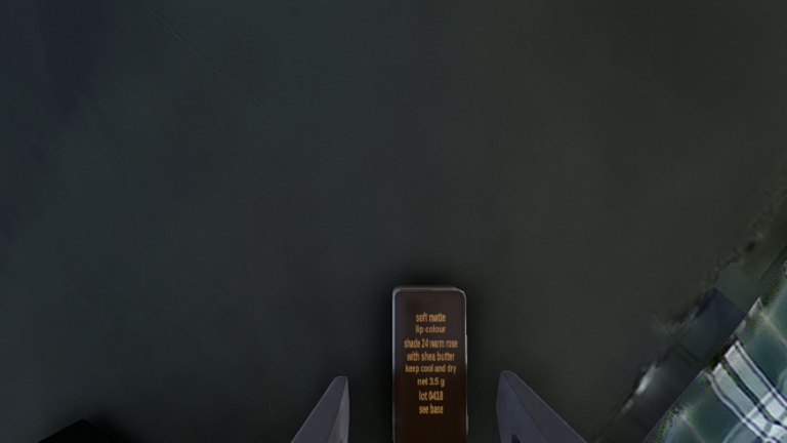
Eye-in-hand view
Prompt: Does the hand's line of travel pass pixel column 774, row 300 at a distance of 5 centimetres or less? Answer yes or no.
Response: No

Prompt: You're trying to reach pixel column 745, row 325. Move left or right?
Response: Right

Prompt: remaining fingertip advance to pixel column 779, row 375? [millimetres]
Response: 6 millimetres

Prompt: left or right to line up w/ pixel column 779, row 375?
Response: Right

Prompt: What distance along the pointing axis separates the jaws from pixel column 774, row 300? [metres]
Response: 0.017 metres

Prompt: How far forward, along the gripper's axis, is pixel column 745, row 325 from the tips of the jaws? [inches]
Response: 0.5 inches

